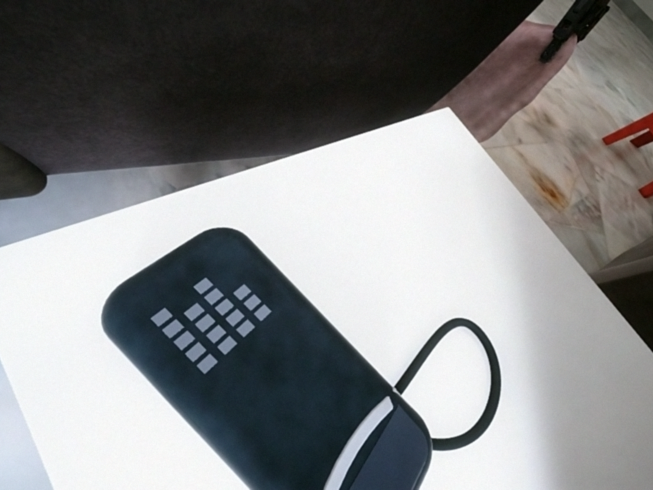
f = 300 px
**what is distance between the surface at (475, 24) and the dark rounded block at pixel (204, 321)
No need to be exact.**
45cm

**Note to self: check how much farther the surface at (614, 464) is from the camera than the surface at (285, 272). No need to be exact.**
3cm

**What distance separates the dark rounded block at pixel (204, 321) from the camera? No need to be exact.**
10cm

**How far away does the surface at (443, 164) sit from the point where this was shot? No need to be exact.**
25cm

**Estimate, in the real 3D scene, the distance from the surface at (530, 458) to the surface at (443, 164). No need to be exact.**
20cm

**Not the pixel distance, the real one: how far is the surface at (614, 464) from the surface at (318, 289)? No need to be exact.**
21cm

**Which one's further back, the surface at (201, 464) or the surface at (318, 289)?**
The surface at (318, 289)

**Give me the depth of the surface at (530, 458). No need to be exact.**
17cm

